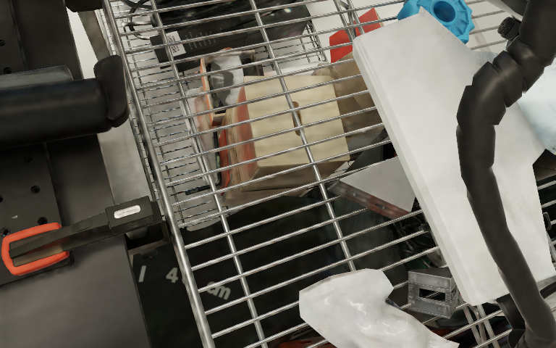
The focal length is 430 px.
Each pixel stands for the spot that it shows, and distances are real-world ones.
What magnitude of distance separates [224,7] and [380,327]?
33.13 inches

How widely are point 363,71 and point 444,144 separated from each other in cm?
5.3

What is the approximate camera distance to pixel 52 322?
0.316 metres

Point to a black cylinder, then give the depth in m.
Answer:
(60, 110), 0.306 m

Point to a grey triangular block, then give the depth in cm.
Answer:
(389, 183), 40.6 cm

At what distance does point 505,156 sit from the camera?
0.191m

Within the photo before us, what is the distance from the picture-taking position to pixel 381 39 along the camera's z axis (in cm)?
20.5

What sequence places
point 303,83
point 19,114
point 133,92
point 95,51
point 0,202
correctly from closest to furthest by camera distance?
point 19,114
point 0,202
point 133,92
point 95,51
point 303,83

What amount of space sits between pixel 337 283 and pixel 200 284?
0.364 meters

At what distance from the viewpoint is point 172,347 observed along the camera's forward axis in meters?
0.661

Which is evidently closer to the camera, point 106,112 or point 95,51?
point 106,112

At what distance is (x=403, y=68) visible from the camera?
0.661 ft

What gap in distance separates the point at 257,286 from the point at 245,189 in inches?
6.33

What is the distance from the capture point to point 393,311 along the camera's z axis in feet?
1.204

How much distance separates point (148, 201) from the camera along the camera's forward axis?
309 millimetres

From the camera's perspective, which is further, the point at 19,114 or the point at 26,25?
the point at 26,25

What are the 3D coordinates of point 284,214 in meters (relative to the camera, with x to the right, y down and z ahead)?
(0.007, 0.038, 0.414)

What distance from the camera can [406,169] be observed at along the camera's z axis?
0.205 meters

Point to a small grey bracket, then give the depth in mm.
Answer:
(446,309), 399 mm

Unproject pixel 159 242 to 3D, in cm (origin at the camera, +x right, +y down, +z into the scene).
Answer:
(-11.3, 6.5, 41.2)
